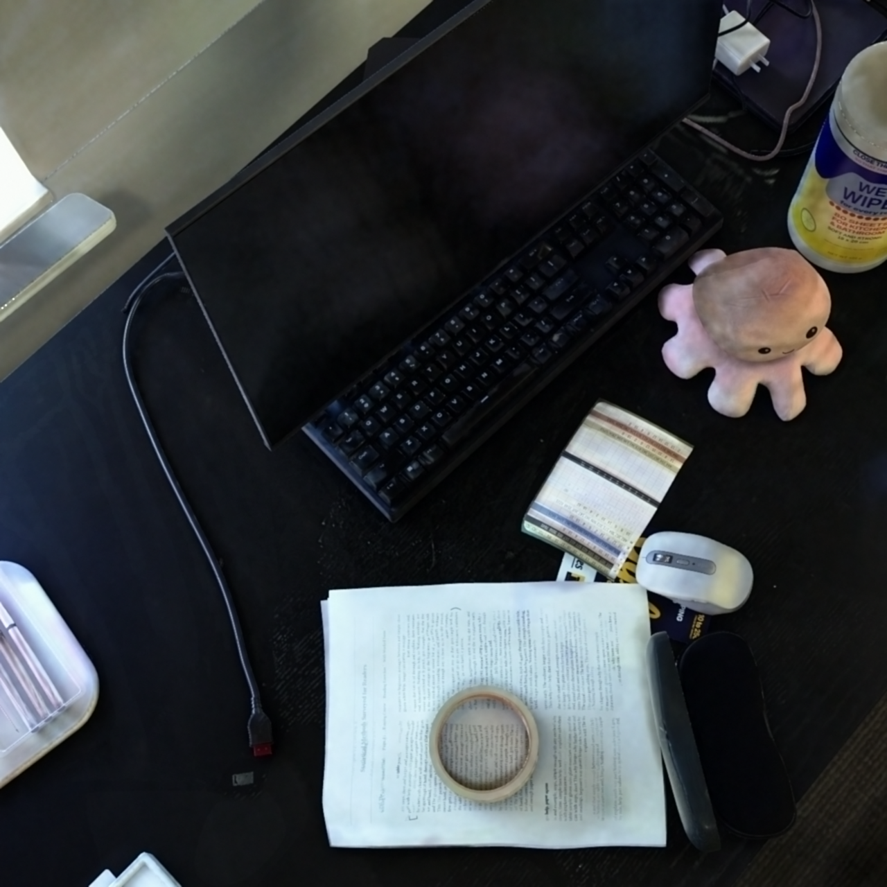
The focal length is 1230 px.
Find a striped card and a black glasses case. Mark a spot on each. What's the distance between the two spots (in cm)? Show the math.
Striped card: at (578, 516), depth ~ 110.5 cm
Black glasses case: at (722, 692), depth ~ 100.1 cm
Offset in the image plane ~ 17.3 cm
Depth offset = 110.5 - 100.1 = 10.4 cm
Straight-line distance = sqrt(offset in the image plane**2 + depth offset**2) = sqrt(17.3**2 + 10.4**2) = 20.2 cm
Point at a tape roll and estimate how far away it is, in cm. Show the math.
Position in the image: (453, 706)
Opposite edges: (443, 703), (524, 784)
Span in pixels = sqrt((524 - 443)**2 + (784 - 703)**2) = 115 px
True span ~ 9.3 cm
Distance = focal length * true span / span in pixels = 1230 * 9.3 / 115 = 99.5 cm
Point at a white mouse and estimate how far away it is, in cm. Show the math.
Position in the image: (724, 586)
Opposite edges: (641, 550), (749, 593)
Span in pixels = sqrt((749 - 641)**2 + (593 - 550)**2) = 116 px
True span ~ 9.8 cm
Distance = focal length * true span / span in pixels = 1230 * 9.8 / 116 = 103.9 cm
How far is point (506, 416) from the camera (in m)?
1.14
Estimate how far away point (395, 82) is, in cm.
82.2
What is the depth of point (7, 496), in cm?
114.6
